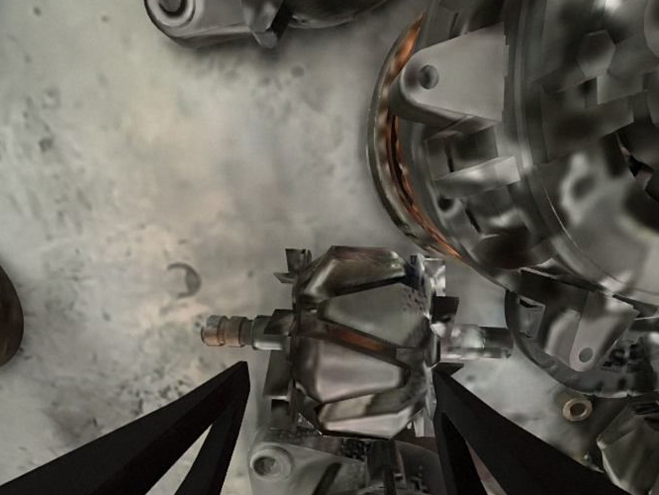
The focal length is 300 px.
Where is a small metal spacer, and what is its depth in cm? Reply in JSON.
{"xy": [568, 404], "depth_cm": 18.6}
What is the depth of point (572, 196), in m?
0.066
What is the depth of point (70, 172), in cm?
16.9
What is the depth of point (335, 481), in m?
0.131
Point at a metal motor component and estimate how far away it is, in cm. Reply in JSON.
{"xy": [339, 344], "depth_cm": 10.1}
